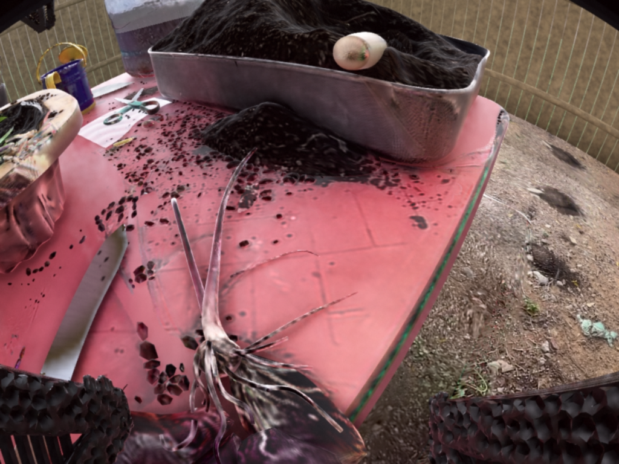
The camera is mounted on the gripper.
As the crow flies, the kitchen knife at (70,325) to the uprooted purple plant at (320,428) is 17.2 centimetres.
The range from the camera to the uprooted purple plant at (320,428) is 13.2 centimetres.
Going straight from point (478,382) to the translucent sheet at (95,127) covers 109.8 centimetres.
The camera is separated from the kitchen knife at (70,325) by 16.7 centimetres.
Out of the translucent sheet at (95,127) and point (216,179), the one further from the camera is the translucent sheet at (95,127).
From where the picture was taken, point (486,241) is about 119.0 centimetres away.
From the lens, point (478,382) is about 78.7 centimetres away.
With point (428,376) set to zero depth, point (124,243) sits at -59.2 centimetres.
